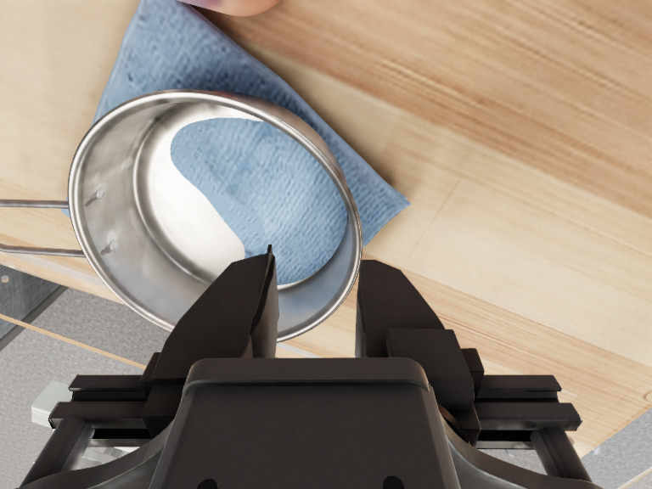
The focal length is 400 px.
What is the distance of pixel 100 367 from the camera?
1175 mm

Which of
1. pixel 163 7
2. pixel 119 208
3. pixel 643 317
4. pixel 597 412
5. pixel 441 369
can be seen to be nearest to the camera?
pixel 441 369

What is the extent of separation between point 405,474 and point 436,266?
0.14 meters

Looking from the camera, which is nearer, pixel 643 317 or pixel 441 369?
pixel 441 369

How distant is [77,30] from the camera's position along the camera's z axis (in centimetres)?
13.7

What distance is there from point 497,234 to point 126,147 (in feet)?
0.47

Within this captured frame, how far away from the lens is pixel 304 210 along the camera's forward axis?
0.15 metres

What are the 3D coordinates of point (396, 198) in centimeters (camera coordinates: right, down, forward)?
(2.5, -1.7, 14.3)

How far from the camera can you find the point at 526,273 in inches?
6.63

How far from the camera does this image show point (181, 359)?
0.240ft

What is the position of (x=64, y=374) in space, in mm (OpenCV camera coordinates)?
(-795, 397, 1211)

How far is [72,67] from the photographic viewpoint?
143 millimetres

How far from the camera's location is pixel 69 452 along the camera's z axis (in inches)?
2.74

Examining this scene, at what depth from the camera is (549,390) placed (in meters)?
0.08

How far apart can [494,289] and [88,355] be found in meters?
1.27

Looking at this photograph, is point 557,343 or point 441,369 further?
point 557,343

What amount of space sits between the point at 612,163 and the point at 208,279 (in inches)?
6.42

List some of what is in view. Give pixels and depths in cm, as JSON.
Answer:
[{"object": "silver metal pan", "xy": [154, 253], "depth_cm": 16.5}]
